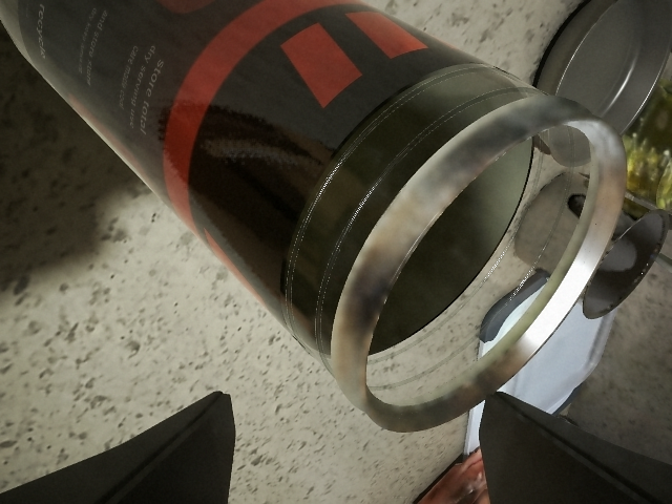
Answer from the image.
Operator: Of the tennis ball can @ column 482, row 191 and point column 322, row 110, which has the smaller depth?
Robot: Point column 322, row 110
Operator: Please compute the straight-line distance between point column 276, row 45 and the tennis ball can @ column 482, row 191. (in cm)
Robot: 6.9 cm
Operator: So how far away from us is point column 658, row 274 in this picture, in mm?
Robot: 729 mm
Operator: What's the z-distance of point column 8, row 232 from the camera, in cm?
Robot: 31.0 cm
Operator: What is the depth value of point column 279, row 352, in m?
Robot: 0.481 m
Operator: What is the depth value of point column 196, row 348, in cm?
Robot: 42.6 cm
